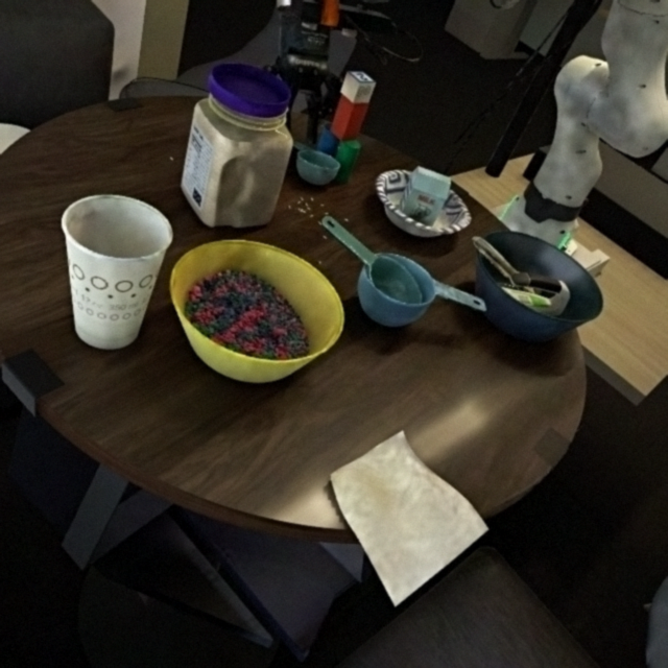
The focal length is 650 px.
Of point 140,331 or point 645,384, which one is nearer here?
point 140,331

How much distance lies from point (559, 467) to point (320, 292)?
6.044ft

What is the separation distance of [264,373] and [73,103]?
1.736m

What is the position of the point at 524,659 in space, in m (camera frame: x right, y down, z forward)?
(0.366, 0.624, 1.248)

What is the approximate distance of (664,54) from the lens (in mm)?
1108

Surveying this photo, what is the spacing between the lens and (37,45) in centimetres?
180.6

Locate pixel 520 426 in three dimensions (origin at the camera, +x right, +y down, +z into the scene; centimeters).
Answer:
(20.6, 10.2, 71.9)

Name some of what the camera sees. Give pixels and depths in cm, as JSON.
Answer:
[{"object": "cream sheet", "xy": [412, 498], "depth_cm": 59.6}, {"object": "large beige jar", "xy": [246, 187], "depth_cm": 77.5}, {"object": "purple lid", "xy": [224, 80], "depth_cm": 74.7}, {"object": "green scoop", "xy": [399, 288], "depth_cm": 79.6}, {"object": "teal measuring cup", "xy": [314, 163], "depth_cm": 96.7}, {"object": "white cup", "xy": [135, 252], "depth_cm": 61.6}]

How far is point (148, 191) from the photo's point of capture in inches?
32.02

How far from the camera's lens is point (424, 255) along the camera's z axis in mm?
908

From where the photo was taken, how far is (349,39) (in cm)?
248.6

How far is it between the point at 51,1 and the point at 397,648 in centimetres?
187.9

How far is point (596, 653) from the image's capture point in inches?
70.46

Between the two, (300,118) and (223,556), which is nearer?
(223,556)

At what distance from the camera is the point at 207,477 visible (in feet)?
1.811

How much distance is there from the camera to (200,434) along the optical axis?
58.1 cm

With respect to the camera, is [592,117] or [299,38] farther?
[592,117]

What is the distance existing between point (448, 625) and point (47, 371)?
0.975 metres
